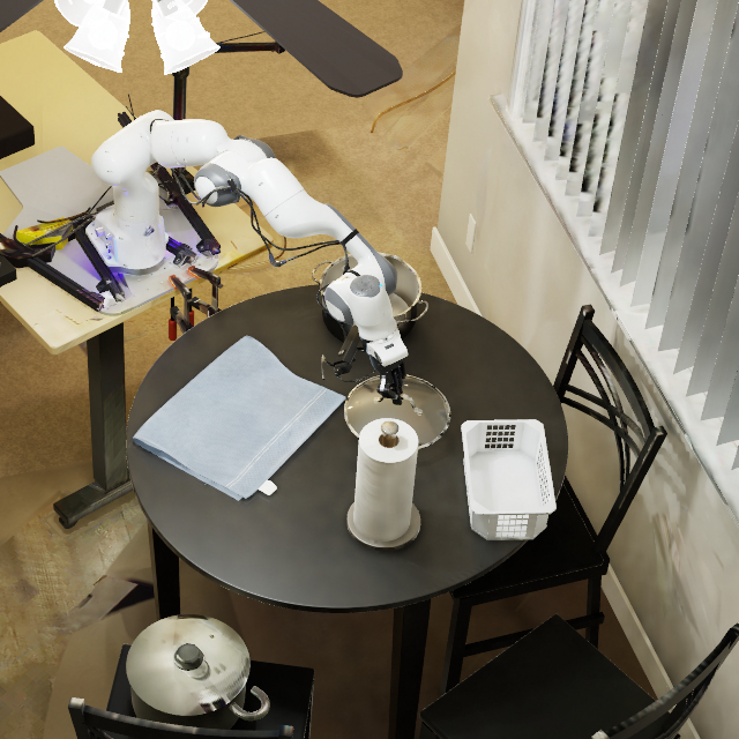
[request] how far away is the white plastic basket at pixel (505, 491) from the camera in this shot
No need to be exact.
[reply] The white plastic basket at pixel (505, 491) sits about 15 ft away.
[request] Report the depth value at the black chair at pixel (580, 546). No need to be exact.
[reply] It's 15 ft away.
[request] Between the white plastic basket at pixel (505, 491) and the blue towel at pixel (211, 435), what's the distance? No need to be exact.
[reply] Somewhere around 2 ft.
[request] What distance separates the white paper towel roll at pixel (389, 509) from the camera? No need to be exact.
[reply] I'd estimate 14 ft.
